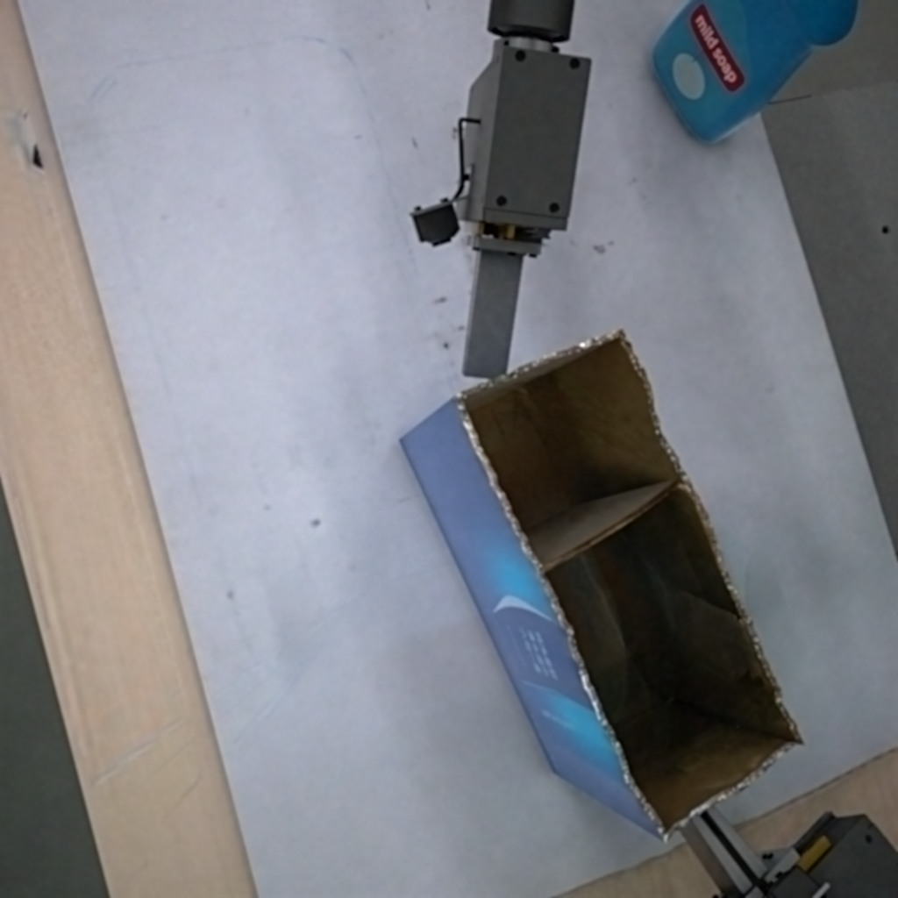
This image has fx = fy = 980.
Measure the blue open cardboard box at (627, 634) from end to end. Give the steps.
Physical span ~ 26.7 cm
Edges: (507, 374), (708, 808)
Apparent span = sqrt((708 - 507)**2 + (808 - 374)**2) = 478 px
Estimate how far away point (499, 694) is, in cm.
64.3
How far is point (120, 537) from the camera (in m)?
0.608
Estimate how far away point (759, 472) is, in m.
0.709
